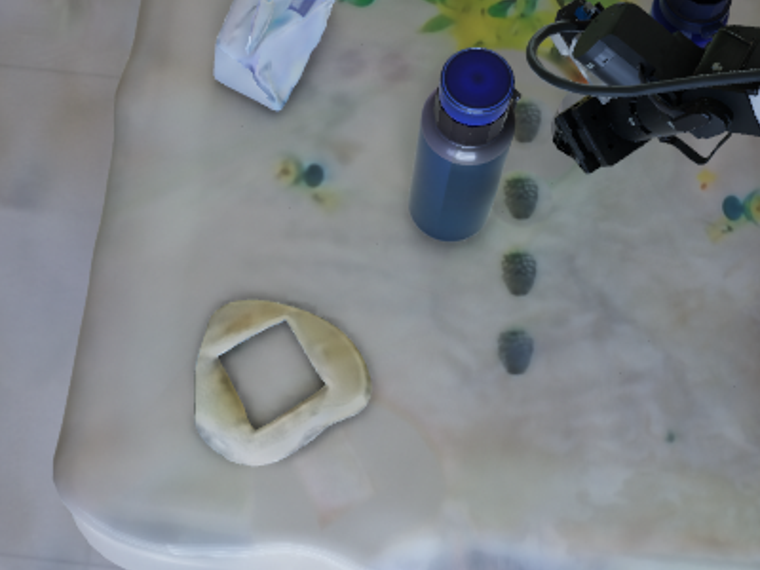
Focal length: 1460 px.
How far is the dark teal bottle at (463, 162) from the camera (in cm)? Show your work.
Physical size ≈ 8.4 cm
Endpoints: (414, 154), (503, 169)
Size in pixels = sqrt((503 - 414)^2 + (169 - 154)^2) = 90 px
Depth = focal length * physical size / size in pixels = 1460 * 8.4 / 90 = 136.3 cm
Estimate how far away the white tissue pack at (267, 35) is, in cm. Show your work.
Physical size ≈ 10.0 cm
Endpoints: (226, 15), (309, 56)
Size in pixels = sqrt((309 - 226)^2 + (56 - 15)^2) = 93 px
Depth = focal length * physical size / size in pixels = 1460 * 10.0 / 93 = 157.0 cm
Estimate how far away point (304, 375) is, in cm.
143.6
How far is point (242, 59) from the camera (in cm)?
147.7
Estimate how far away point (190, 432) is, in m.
1.417
